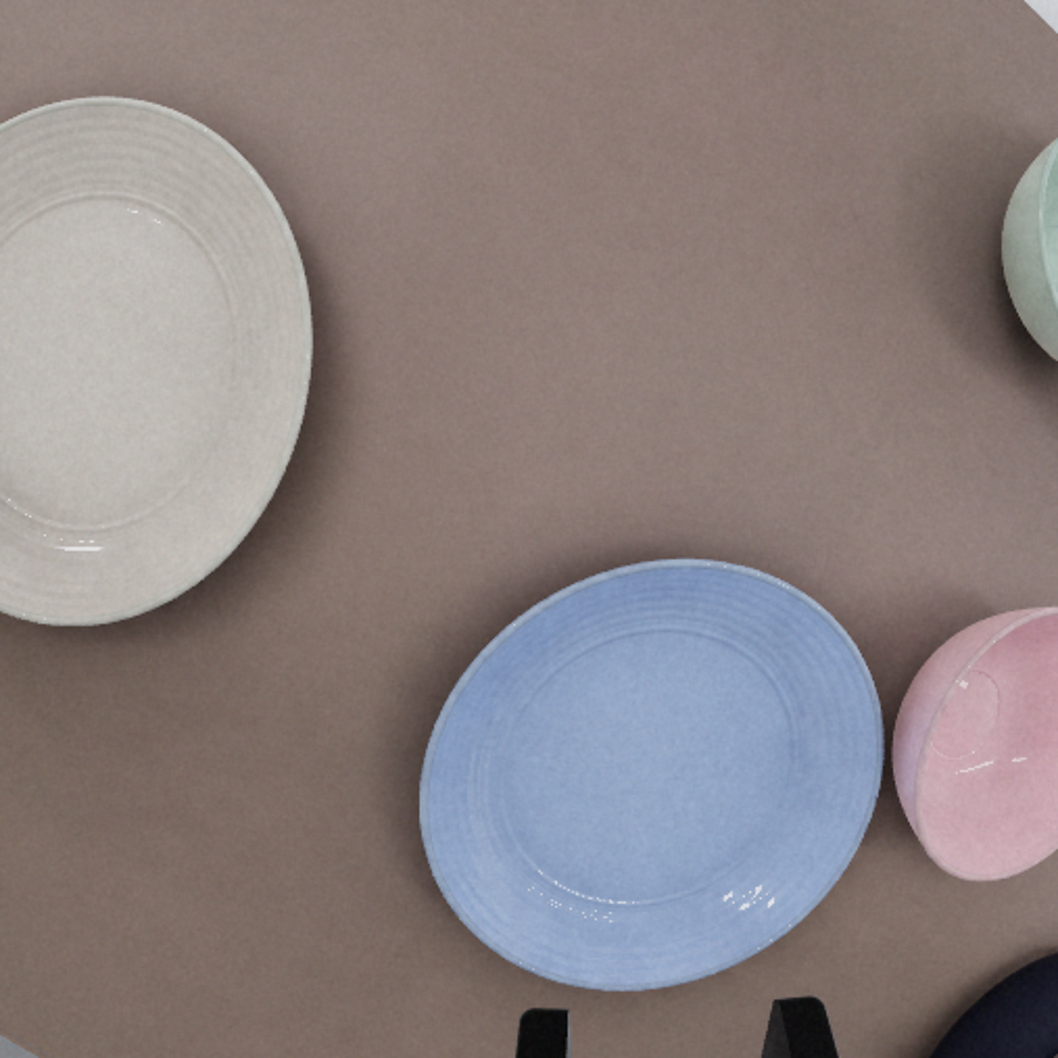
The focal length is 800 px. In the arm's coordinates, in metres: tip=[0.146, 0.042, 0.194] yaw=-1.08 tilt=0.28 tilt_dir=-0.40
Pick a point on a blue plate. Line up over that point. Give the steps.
Blue plate: at (720, 708)
Spot straight below the gripper: (505, 650)
Error right in the image: about 0.094 m
Error up in the image: about -0.037 m
Image right, in the arm's axes = (cos(yaw), sin(yaw)) = (cos(-1.08), sin(-1.08)) = (0.471, -0.882)
Image up, in the arm's axes = (-sin(yaw), cos(yaw)) = (0.882, 0.471)
Move = error right * image right + error up * image up = 0.094 * (0.471, -0.882) + (-0.037) * (0.882, 0.471) = (0.012, -0.100) m
Target = tip + move = (0.146, 0.042) + (0.012, -0.100) = (0.158, -0.058) m
Length of the move = sqrt(0.012^2 + (-0.100)^2) = 0.101 m
Lined up to begin with (within 0.02 m)? 0.101 >= 0.02, so no
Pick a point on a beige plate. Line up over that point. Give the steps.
Beige plate: at (15, 351)
Spot straight below the gripper: (505, 650)
Error right in the image: about -0.198 m
Error up in the image: about 0.117 m
Image right, in the arm's axes = (cos(yaw), sin(yaw)) = (cos(-1.08), sin(-1.08)) = (0.471, -0.882)
Image up, in the arm's axes = (-sin(yaw), cos(yaw)) = (0.882, 0.471)
Move = error right * image right + error up * image up = -0.198 * (0.471, -0.882) + 0.117 * (0.882, 0.471) = (0.010, 0.230) m
Target = tip + move = (0.146, 0.042) + (0.010, 0.230) = (0.156, 0.272) m
Length of the move = sqrt(0.010^2 + 0.230^2) = 0.230 m
Lined up to begin with (within 0.02 m)? 0.230 >= 0.02, so no
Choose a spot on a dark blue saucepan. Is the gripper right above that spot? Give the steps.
Dark blue saucepan: at (1044, 994)
Spot straight below the gripper: (505, 650)
Error right in the image: about 0.301 m
Error up in the image: about -0.245 m
Image right, in the arm's axes = (cos(yaw), sin(yaw)) = (cos(-1.08), sin(-1.08)) = (0.471, -0.882)
Image up, in the arm's axes = (-sin(yaw), cos(yaw)) = (0.882, 0.471)
Move = error right * image right + error up * image up = 0.301 * (0.471, -0.882) + (-0.245) * (0.882, 0.471) = (-0.074, -0.381) m
Target = tip + move = (0.146, 0.042) + (-0.074, -0.381) = (0.072, -0.339) m
Length of the move = sqrt((-0.074)^2 + (-0.381)^2) = 0.388 m
Lined up (within 0.02 m)? 0.388 >= 0.02, so no
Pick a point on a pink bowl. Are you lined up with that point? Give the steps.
Pink bowl: at (1023, 756)
Spot straight below the gripper: (505, 650)
Error right in the image: about 0.267 m
Error up in the image: about -0.086 m
Image right, in the arm's axes = (cos(yaw), sin(yaw)) = (cos(-1.08), sin(-1.08)) = (0.471, -0.882)
Image up, in the arm's axes = (-sin(yaw), cos(yaw)) = (0.882, 0.471)
Move = error right * image right + error up * image up = 0.267 * (0.471, -0.882) + (-0.086) * (0.882, 0.471) = (0.050, -0.276) m
Target = tip + move = (0.146, 0.042) + (0.050, -0.276) = (0.196, -0.234) m
Length of the move = sqrt(0.050^2 + (-0.276)^2) = 0.280 m
Lined up (within 0.02 m)? 0.280 >= 0.02, so no
